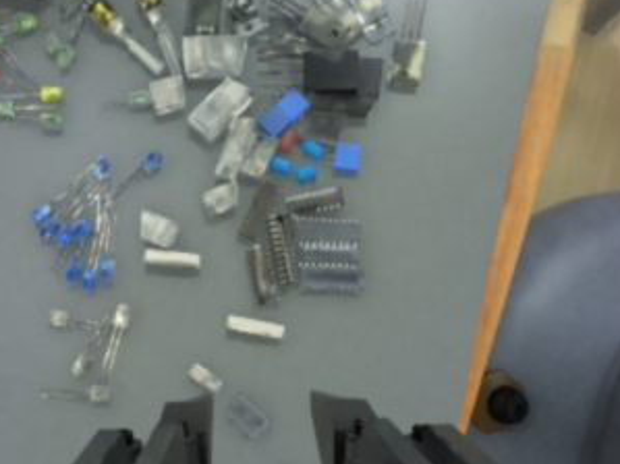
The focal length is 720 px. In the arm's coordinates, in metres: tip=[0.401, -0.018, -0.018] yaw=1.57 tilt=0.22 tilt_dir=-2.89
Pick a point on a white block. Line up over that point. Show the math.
White block: at (239, 322)
Where the gripper would land: (263, 385)
Error right in the image ≈ -0.009 m
Error up in the image ≈ 0.025 m
Image right, in the arm's axes = (cos(yaw), sin(yaw)) = (cos(1.57), sin(1.57)) = (0.001, 1.000)
Image up, in the arm's axes = (-sin(yaw), cos(yaw)) = (-1.000, 0.001)
Move = error right × image right + error up × image up = -0.009 × (0.001, 1.000) + 0.025 × (-1.000, 0.001) = (-0.025, -0.009) m
Target = tip + move = (0.401, -0.018) + (-0.025, -0.009) = (0.376, -0.027) m
Length of the move = √((-0.025)² + (-0.009)²) = 0.027 m
Lined up already (within 0.02 m)? 0.027 ≥ 0.02, so no
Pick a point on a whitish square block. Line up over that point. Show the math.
Whitish square block: at (171, 96)
Where the gripper would land: (263, 385)
Error right in the image ≈ -0.034 m
Error up in the image ≈ 0.115 m
Image right, in the arm's axes = (cos(yaw), sin(yaw)) = (cos(1.57), sin(1.57)) = (0.001, 1.000)
Image up, in the arm's axes = (-sin(yaw), cos(yaw)) = (-1.000, 0.001)
Move = error right × image right + error up × image up = -0.034 × (0.001, 1.000) + 0.115 × (-1.000, 0.001) = (-0.115, -0.034) m
Target = tip + move = (0.401, -0.018) + (-0.115, -0.034) = (0.286, -0.052) m
Length of the move = √((-0.115)² + (-0.034)²) = 0.120 m
Lined up already (within 0.02 m)? 0.120 ≥ 0.02, so no
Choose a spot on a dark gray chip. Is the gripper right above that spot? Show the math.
Dark gray chip: at (328, 257)
Where the gripper would land: (263, 385)
Error right in the image ≈ 0.026 m
Error up in the image ≈ 0.049 m
Image right, in the arm's axes = (cos(yaw), sin(yaw)) = (cos(1.57), sin(1.57)) = (0.001, 1.000)
Image up, in the arm's axes = (-sin(yaw), cos(yaw)) = (-1.000, 0.001)
Move = error right × image right + error up × image up = 0.026 × (0.001, 1.000) + 0.049 × (-1.000, 0.001) = (-0.049, 0.026) m
Target = tip + move = (0.401, -0.018) + (-0.049, 0.026) = (0.352, 0.008) m
Length of the move = √((-0.049)² + 0.026²) = 0.055 m
Lined up (within 0.02 m)? 0.055 ≥ 0.02, so no
